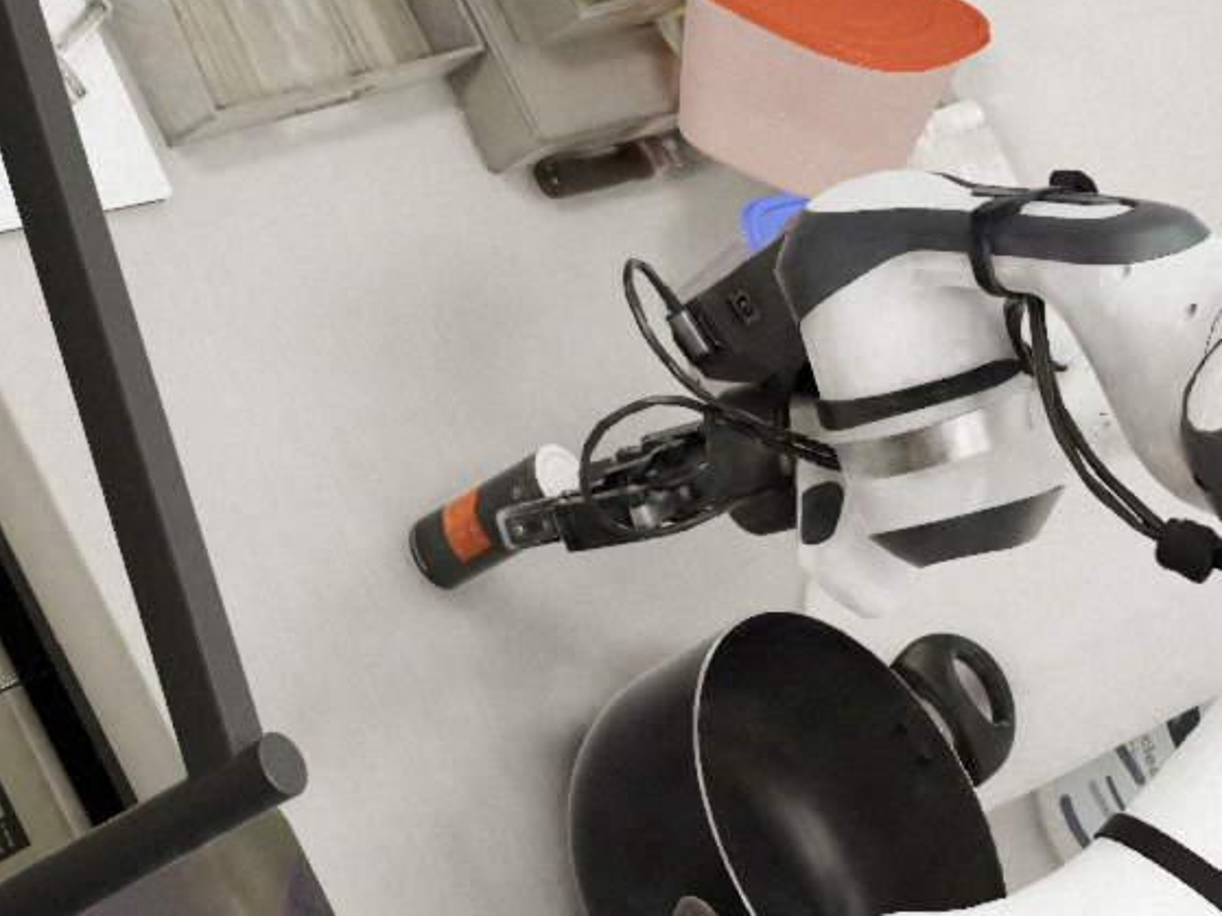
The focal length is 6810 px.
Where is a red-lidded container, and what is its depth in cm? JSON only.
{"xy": [807, 132], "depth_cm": 363.8}
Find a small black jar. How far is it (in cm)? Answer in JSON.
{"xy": [460, 558], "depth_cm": 340.2}
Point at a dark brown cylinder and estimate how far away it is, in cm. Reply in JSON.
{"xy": [628, 156], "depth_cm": 370.4}
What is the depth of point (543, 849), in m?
3.39
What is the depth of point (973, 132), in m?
3.79
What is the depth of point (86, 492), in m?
3.24
